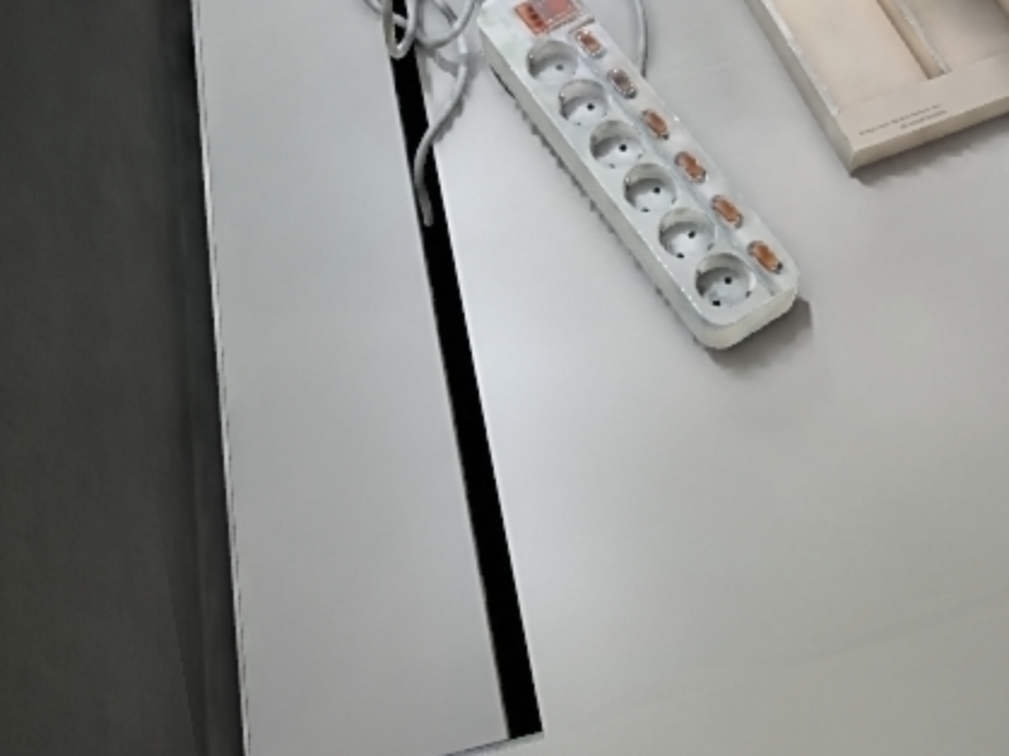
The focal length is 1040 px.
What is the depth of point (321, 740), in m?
0.59
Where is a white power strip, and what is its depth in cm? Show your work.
Location: (685, 246)
Opposite edges: (584, 187), (676, 117)
Apparent size = √((676 - 584)² + (187 - 117)²) = 116 px
True size ≈ 8.0 cm
Depth = focal length × true size / apparent size = 1040 × 8.0 / 116 = 71.7 cm
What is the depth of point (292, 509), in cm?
64.8
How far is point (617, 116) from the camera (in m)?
0.72
